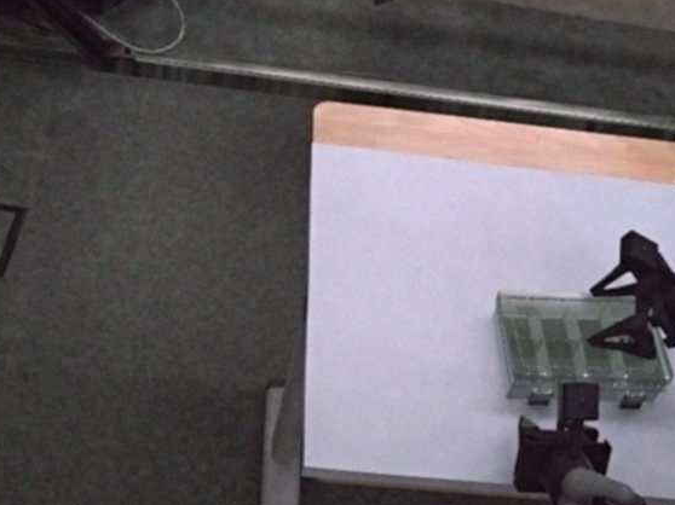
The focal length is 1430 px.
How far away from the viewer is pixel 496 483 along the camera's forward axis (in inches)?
64.66

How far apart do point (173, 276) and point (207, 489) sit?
43.8 centimetres

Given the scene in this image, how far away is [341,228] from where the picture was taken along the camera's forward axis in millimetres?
1838

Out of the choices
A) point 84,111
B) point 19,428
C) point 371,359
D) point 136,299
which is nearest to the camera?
point 371,359

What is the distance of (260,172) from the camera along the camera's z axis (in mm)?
2794

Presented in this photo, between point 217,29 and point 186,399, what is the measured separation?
0.921 m

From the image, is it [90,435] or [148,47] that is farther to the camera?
[148,47]

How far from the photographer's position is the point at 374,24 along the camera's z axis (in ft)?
10.205

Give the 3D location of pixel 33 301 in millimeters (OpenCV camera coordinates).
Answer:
(-535, 86, 2521)

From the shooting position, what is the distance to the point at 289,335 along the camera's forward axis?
2.567 metres

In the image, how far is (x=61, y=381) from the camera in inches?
95.71

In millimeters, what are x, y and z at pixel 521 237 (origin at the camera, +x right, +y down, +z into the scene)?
(243, -20, 1880)

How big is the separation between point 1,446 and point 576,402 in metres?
1.144

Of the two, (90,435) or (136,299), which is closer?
(90,435)

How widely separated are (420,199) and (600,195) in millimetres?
258

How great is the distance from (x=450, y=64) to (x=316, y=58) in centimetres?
29.5

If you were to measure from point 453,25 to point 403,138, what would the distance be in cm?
122.5

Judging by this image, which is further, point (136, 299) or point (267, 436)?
point (136, 299)

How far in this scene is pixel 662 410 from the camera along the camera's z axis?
1.743 meters

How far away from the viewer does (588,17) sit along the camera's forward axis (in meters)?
3.252

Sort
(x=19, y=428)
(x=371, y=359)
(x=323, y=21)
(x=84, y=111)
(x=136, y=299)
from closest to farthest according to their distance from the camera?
(x=371, y=359) < (x=19, y=428) < (x=136, y=299) < (x=84, y=111) < (x=323, y=21)

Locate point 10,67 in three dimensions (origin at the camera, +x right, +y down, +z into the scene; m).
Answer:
(-0.654, -0.371, 2.855)

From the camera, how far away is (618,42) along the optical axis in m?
3.209
